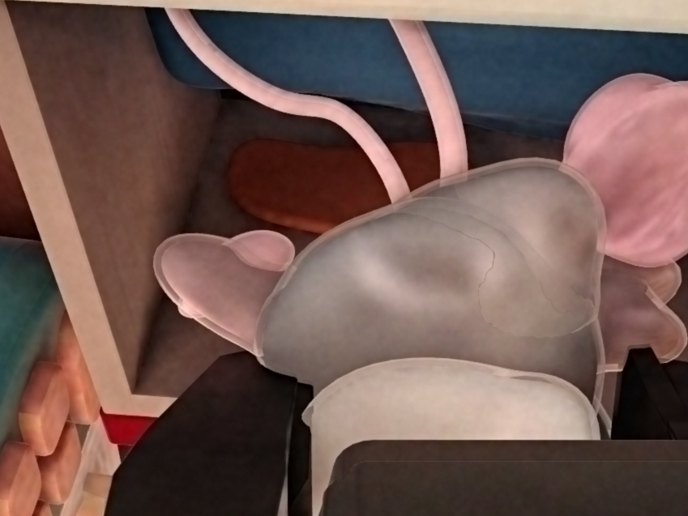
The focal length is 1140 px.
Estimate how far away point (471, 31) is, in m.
0.17
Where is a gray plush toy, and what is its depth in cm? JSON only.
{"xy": [507, 332], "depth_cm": 11.4}
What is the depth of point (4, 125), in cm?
14.1
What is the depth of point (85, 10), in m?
0.15
